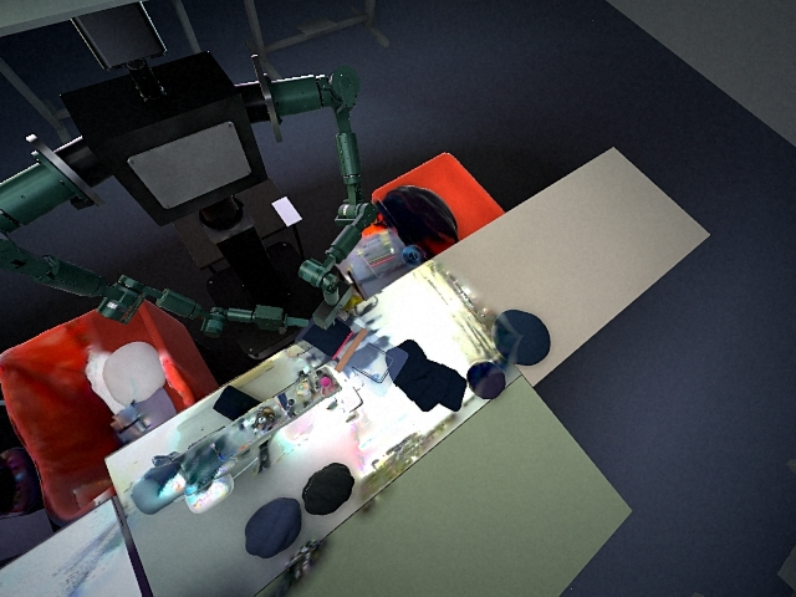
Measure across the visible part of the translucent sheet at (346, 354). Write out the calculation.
True size ≈ 18.3 cm
Edge pixels: (337, 371), (363, 328)
Size in the image = √((363 − 337)² + (371 − 328)²) = 50 px
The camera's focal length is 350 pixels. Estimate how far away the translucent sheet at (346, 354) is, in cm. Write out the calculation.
Distance = focal length × true size ÷ size in the image = 350 × 18.3 ÷ 50 = 128.1 cm
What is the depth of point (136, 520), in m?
1.028
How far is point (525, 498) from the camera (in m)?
1.168
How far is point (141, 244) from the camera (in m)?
2.171
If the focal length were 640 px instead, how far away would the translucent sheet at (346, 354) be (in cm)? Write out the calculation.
Distance = focal length × true size ÷ size in the image = 640 × 18.3 ÷ 50 = 234.2 cm
